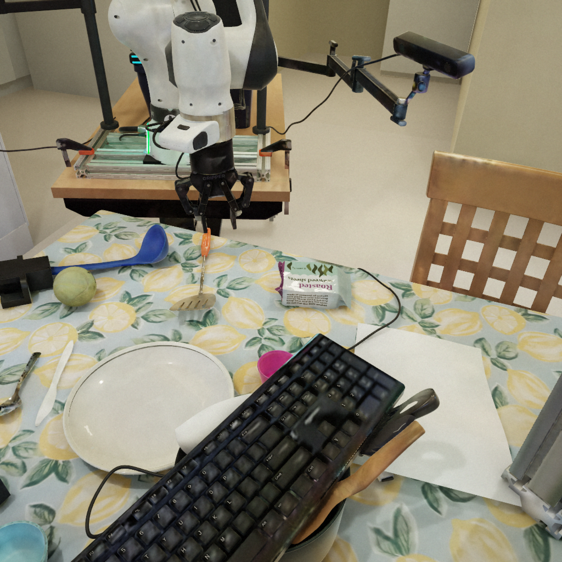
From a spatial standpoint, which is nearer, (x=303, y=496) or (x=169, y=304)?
(x=303, y=496)

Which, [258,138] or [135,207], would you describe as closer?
[135,207]

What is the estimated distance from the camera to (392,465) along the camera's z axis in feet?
1.94

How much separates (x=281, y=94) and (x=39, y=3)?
0.93 m

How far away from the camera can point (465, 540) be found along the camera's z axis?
542 millimetres

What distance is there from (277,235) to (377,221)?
0.56 metres

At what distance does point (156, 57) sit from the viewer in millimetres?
1125

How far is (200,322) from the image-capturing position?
817 mm

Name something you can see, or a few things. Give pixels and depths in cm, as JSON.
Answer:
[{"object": "chair", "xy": [509, 184], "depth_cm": 90.8}, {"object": "thin white utensil", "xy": [48, 400], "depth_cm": 67.5}, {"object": "black keyboard", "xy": [260, 482], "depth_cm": 47.9}, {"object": "green ball", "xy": [74, 281], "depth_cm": 79.9}, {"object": "seaweed snack pack", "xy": [325, 291], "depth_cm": 83.1}]

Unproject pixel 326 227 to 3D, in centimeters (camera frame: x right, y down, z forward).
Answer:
(24.0, -28.1, 257.7)

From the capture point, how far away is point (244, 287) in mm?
898

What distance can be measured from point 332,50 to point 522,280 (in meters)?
0.71

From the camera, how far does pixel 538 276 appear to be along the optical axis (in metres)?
2.27

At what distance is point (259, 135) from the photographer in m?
1.47

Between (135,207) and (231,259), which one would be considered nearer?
(231,259)

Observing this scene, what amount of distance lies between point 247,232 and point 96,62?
1.25 m

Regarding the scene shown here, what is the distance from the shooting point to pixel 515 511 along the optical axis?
22.46 inches

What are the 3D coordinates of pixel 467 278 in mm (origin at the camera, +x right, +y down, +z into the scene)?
(852, -11, 2246)
